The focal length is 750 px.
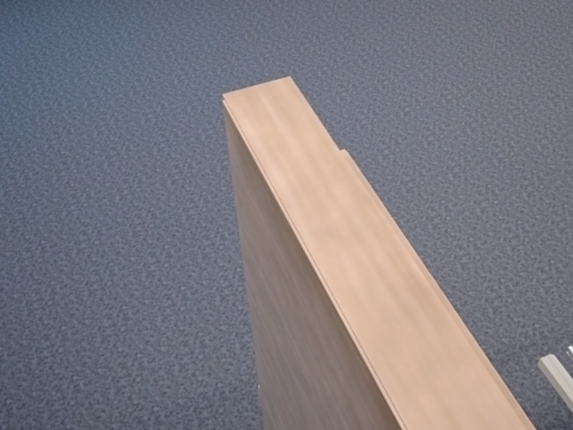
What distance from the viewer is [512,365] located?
1831 mm

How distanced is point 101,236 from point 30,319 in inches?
12.36

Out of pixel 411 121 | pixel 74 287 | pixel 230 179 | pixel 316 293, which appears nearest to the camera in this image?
pixel 316 293

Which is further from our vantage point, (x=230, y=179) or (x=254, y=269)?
(x=230, y=179)

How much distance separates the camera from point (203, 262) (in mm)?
2094

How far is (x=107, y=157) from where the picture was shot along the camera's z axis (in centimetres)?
240.2

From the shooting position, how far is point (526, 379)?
1.803 metres

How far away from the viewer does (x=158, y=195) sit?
7.476ft

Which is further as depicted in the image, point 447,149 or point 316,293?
point 447,149

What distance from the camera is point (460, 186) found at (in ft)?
7.397

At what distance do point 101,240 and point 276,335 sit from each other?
1447mm

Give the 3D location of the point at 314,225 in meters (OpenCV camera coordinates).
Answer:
(0.022, 0.008, 0.593)

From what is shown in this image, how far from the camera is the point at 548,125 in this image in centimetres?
242.5

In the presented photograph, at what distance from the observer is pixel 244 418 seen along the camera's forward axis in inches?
69.59

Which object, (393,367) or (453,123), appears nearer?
(393,367)

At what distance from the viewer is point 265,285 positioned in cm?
78.6

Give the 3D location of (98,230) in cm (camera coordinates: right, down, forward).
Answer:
(-54.3, 4.4, 219.2)

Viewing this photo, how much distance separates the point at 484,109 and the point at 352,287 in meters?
2.079

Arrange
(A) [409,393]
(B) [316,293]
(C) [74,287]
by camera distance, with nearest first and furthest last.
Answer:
(A) [409,393], (B) [316,293], (C) [74,287]

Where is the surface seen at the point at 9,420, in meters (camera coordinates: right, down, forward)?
(-0.653, 0.483, 1.791)

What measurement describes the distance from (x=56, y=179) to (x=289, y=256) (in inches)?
73.19

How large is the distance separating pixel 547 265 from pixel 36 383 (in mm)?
1365

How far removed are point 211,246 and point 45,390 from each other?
0.582m
